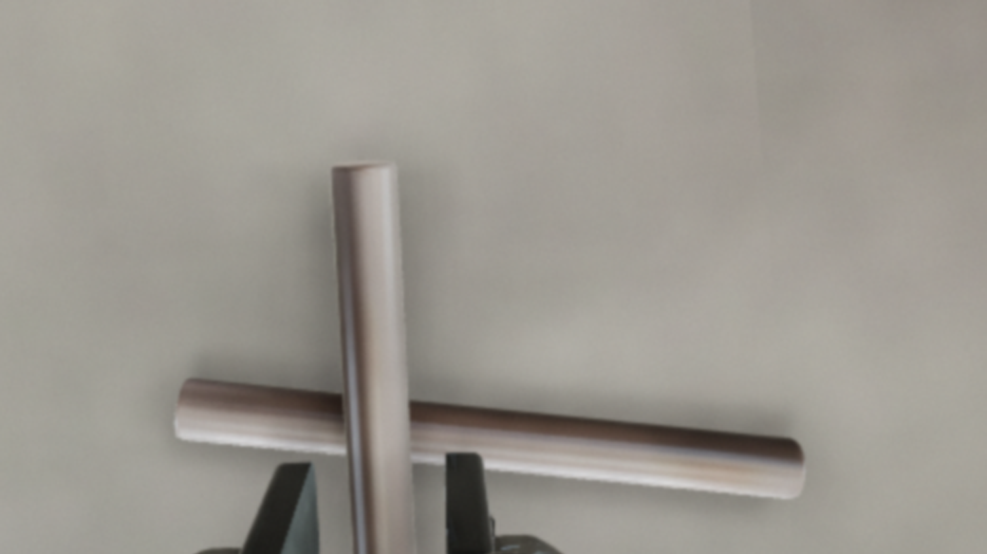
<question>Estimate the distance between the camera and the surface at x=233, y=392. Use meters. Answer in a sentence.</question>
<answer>It's roughly 0.175 meters from the lens.</answer>
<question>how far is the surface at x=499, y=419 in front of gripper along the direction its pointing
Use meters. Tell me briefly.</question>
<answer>Approx. 0.017 meters.</answer>
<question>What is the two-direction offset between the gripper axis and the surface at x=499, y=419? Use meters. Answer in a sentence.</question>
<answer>Move 0.022 meters right and 0.011 meters up.</answer>
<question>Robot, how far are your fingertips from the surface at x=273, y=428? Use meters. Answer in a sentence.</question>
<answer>I estimate 0.028 meters.</answer>
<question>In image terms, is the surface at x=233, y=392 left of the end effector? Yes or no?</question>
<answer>Yes</answer>
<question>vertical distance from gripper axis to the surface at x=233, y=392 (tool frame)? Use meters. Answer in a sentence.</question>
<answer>Moving 0.016 meters up aligns it.</answer>
